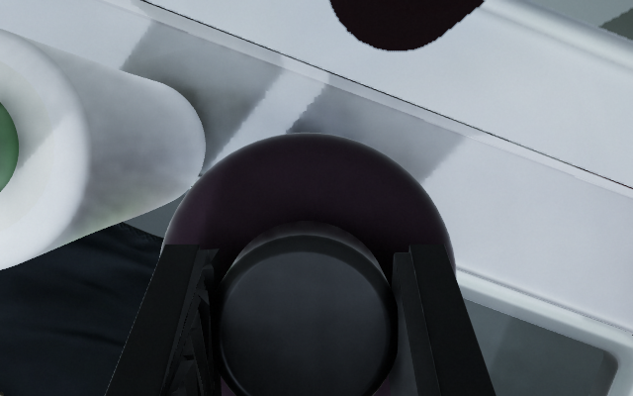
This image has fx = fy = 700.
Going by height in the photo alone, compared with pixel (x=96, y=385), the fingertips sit higher.
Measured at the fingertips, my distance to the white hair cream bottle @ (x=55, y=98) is 90 millimetres.
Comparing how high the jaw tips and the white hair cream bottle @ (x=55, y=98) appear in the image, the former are lower.
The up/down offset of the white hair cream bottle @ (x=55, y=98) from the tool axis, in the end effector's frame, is 20 millimetres up.
